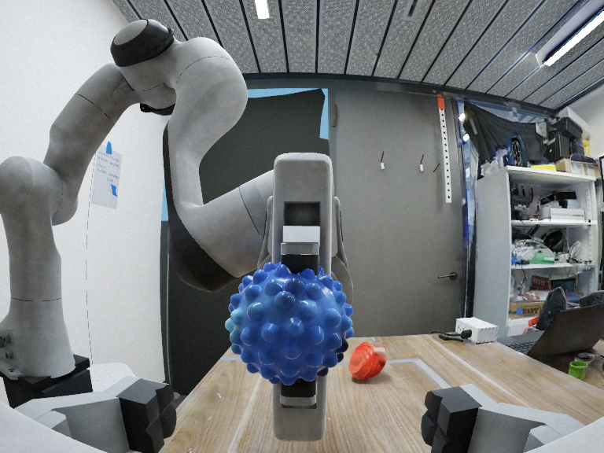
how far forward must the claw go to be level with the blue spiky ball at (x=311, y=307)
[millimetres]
40
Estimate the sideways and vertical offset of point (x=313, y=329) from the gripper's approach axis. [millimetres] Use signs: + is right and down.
[5, -17]
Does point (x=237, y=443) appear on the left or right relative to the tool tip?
left
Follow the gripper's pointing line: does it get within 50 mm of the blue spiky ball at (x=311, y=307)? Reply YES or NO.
YES
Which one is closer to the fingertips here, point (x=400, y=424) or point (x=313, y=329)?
point (x=313, y=329)
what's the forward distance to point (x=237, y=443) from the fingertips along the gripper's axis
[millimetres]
261
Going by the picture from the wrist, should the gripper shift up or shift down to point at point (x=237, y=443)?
down
